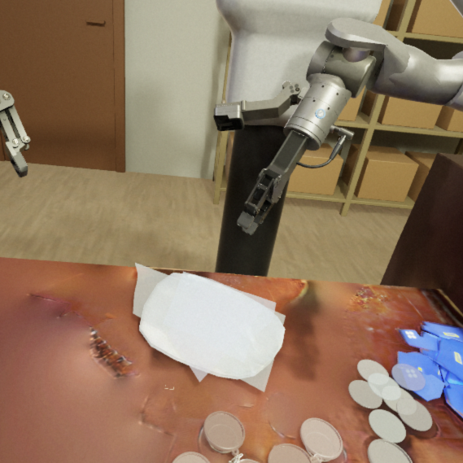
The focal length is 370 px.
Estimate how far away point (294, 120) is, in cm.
51.1
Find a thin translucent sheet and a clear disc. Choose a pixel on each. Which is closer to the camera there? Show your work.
Thin translucent sheet: pixel (207, 302), depth: about 51.9 cm
Clear disc: pixel (382, 389), depth: about 43.5 cm
Comparison: 43.5 < 51.9
Answer: clear disc
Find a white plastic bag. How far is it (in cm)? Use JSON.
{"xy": [264, 355], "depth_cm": 45.4}
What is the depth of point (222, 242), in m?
0.858
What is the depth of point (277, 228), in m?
0.827
